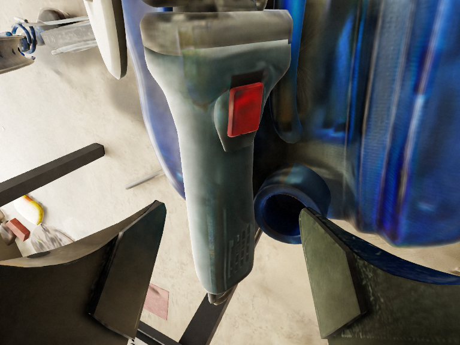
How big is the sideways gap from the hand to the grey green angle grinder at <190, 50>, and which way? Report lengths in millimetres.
Left: 19mm
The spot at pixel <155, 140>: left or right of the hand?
Left
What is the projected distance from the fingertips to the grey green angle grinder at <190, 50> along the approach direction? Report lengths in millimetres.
28mm
